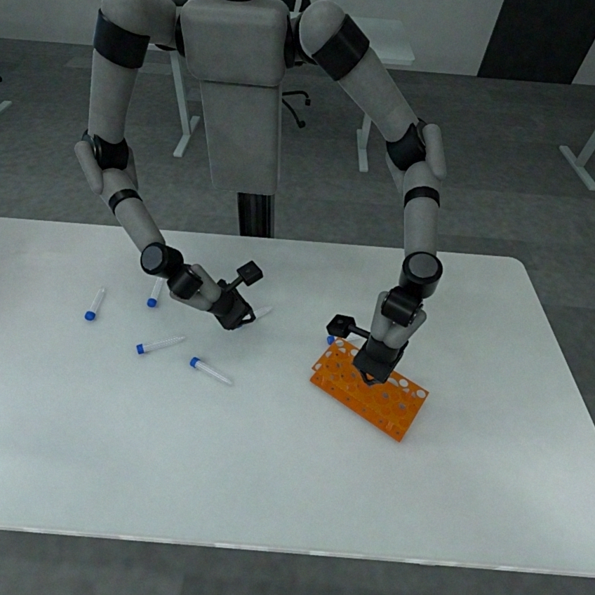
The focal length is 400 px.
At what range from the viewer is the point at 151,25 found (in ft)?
2.31

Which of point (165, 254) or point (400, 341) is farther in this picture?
point (165, 254)

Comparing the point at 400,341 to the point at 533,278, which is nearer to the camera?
the point at 400,341

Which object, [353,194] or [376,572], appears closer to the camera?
[376,572]

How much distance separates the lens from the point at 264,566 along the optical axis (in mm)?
1281

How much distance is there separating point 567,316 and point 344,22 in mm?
1954

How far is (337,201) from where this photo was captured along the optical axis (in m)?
2.55

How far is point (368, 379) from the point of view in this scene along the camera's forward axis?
0.79m

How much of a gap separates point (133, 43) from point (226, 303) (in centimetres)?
49.7

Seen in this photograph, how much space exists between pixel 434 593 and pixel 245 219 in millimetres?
1296

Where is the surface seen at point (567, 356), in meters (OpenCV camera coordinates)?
(1.244, 0.267, 1.867)

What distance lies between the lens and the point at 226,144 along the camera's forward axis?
36.57 inches

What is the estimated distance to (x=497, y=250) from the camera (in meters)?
2.33

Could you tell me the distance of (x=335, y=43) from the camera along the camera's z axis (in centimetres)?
66.0

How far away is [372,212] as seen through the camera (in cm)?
249.5

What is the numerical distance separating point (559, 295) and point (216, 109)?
2.03 m

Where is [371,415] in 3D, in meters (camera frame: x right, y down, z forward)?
(0.148, 0.235, 0.814)
